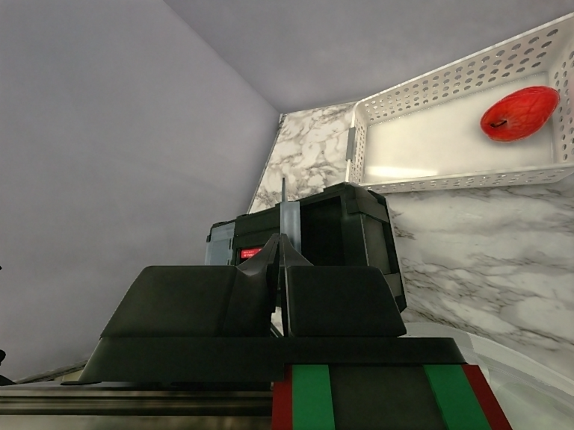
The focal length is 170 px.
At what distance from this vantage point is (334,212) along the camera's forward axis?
0.843 ft

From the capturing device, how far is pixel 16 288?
1.303 ft

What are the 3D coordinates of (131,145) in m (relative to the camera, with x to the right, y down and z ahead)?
(-0.427, -0.189, 0.455)

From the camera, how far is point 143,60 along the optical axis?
42.5 centimetres

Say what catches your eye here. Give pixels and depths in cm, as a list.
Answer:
- red fake fruit (531, 107): 22.3 cm
- white plastic basket (453, 132): 32.4 cm

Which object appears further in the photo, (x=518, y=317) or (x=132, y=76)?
(x=132, y=76)

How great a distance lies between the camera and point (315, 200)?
0.832 feet

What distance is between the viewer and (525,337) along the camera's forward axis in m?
0.23

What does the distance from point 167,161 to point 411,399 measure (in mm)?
659

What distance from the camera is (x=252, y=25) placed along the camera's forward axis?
15.52 inches

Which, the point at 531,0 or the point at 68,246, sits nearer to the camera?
the point at 531,0

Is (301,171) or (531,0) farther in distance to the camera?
(301,171)

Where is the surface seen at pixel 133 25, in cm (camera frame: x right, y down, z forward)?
(-36.8, -45.4, 39.8)

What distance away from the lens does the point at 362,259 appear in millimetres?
194

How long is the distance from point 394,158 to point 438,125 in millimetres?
94

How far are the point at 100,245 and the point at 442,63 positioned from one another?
93.5cm

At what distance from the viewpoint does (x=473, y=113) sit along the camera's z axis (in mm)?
312

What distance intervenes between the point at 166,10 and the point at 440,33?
2.058 feet
